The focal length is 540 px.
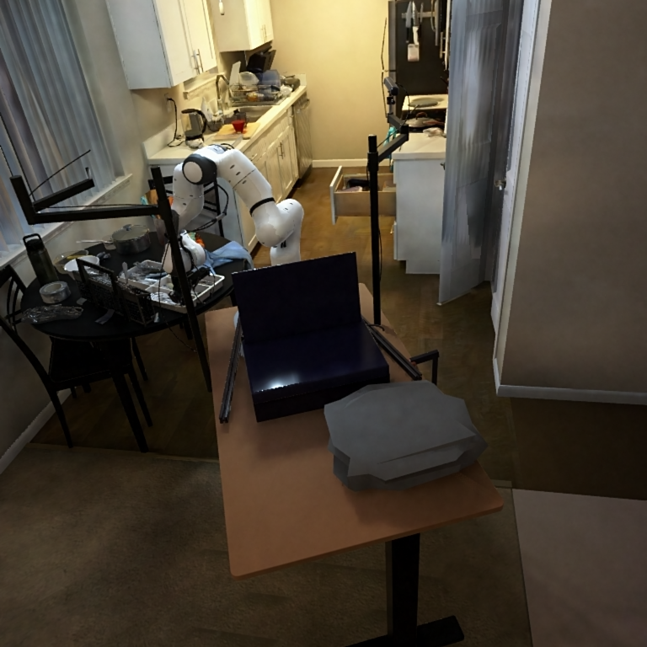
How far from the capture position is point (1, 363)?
2589 mm

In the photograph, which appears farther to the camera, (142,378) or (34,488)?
(142,378)

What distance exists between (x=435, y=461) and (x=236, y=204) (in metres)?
2.981

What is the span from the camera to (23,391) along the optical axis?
273.6 centimetres

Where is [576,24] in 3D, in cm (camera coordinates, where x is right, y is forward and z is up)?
(87.4, 185.5, 103.1)

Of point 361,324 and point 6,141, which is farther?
point 6,141

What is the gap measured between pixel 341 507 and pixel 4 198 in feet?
7.567

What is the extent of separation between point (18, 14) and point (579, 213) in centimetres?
282.0

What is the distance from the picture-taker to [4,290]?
2.594 m

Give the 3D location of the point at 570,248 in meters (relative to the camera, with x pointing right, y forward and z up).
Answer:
(1.057, 2.297, 0.322)

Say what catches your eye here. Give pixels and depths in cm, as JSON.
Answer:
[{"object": "grey tape roll", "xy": [50, 291], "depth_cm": 246.5}, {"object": "chair", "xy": [72, 366], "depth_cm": 252.2}, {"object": "crumpled clear bag", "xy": [46, 315], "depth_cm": 233.5}, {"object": "laptop", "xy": [302, 352], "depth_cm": 170.1}]

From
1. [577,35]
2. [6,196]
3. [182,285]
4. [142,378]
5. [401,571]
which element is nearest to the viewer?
[401,571]

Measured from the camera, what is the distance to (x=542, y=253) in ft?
7.660

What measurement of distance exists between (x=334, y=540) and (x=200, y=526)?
116.2cm

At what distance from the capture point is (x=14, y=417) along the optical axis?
2686 mm

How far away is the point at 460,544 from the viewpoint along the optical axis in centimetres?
209.7

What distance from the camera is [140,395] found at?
2.680 metres

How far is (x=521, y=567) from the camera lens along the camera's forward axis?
200.1 cm
